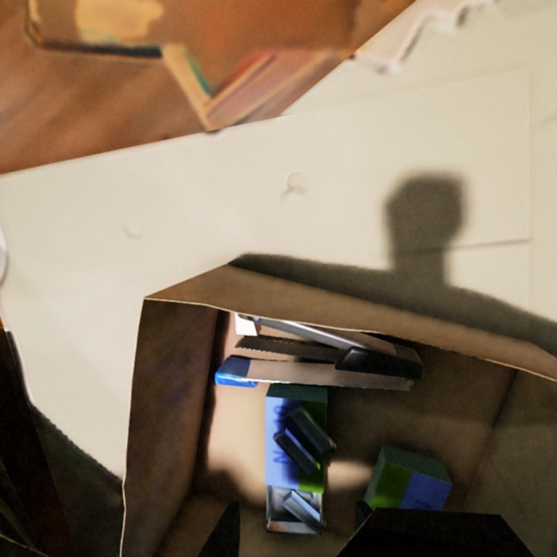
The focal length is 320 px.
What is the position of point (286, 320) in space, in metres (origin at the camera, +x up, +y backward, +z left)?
(-0.011, -0.088, -0.002)

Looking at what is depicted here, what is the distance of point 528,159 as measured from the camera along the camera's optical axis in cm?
13.0

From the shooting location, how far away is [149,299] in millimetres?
97

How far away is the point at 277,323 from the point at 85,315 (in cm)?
11.8

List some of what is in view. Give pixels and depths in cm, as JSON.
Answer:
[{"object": "stapler", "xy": [393, 364], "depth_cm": 14.0}, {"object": "staple strip", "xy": [296, 504], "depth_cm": 17.0}]

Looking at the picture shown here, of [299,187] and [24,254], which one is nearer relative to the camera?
[299,187]

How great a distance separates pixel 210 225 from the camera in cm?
16.0

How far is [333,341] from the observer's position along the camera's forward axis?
0.145m

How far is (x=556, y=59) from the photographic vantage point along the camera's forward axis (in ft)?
0.399

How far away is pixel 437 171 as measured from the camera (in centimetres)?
13.7

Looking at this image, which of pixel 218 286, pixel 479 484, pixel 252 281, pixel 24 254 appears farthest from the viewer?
pixel 24 254

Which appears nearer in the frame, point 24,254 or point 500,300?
point 500,300

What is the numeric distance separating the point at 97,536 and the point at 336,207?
27.4 cm

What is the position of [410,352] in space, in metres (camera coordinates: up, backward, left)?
(-0.034, -0.149, -0.061)

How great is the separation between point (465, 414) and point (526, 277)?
2.85 inches

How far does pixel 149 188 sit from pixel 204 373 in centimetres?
9.9

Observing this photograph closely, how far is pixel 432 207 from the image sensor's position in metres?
0.141

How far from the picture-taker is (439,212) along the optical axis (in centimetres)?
14.1
